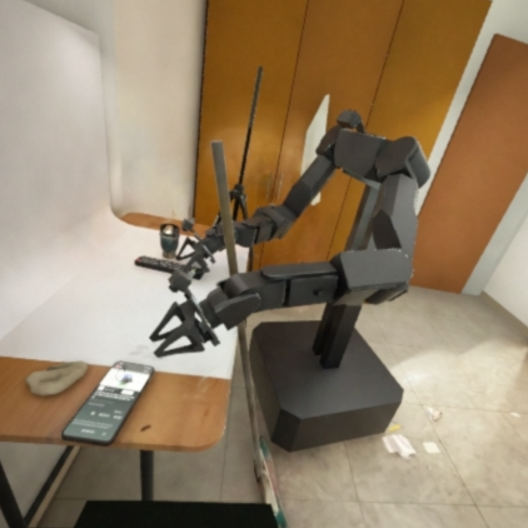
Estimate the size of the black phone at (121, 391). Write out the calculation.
Physical span: about 16.1 cm
Opposite edges: (82, 442), (143, 364)
Span in pixels = sqrt((143 - 82)^2 + (442 - 364)^2) = 99 px
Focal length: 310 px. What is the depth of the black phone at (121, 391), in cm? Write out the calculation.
Depth = focal length * physical span / span in pixels = 310 * 16.1 / 99 = 50.4 cm
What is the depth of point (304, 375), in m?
1.35
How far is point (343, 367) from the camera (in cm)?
145.4
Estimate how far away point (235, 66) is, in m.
1.69
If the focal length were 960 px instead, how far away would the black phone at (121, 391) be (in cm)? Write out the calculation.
Depth = focal length * physical span / span in pixels = 960 * 16.1 / 99 = 156.1 cm
